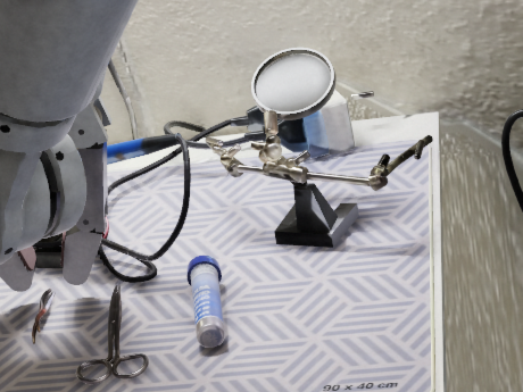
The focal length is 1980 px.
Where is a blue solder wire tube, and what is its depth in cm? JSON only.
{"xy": [207, 311], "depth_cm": 153.4}
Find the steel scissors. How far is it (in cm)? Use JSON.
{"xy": [111, 325], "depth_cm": 157.7}
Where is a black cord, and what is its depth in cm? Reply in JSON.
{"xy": [187, 174], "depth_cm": 155.9}
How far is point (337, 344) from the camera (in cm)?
150.0
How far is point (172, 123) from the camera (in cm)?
183.4
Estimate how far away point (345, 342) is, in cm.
150.1
